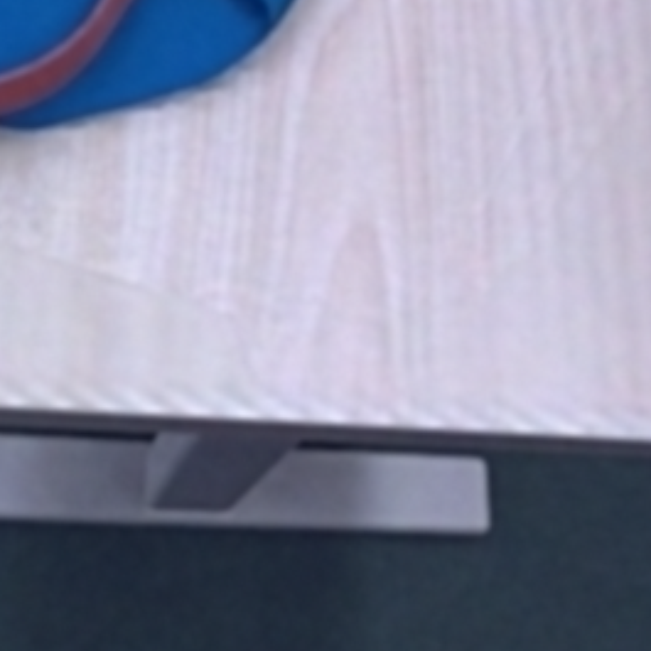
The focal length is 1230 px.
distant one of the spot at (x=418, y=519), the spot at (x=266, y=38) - the spot at (x=418, y=519)
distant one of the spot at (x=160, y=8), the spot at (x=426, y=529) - the spot at (x=426, y=529)
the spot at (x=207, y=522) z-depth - 986 mm
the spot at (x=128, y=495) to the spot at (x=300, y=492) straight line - 138 mm
